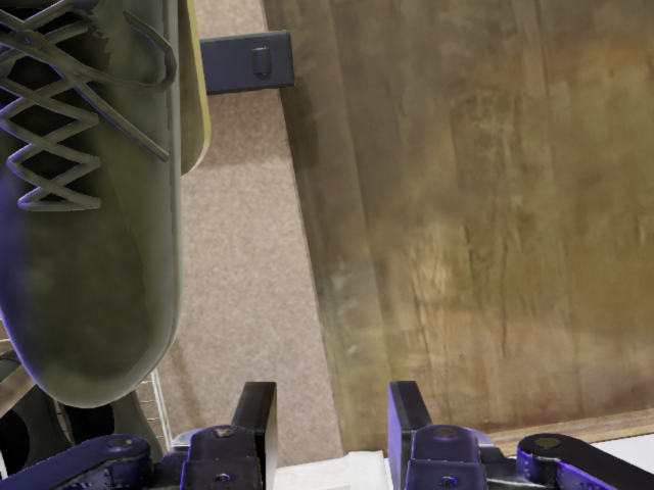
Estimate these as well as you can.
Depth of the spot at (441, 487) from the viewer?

10.4 cm.

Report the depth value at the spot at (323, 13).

103.4 cm.

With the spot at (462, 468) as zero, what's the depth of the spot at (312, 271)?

100.7 cm.

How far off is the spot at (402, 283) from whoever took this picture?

112.3 cm.

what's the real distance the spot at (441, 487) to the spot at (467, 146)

101.0 cm.

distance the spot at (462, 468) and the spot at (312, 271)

100.8 cm.

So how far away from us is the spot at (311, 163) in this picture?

108.2 cm.

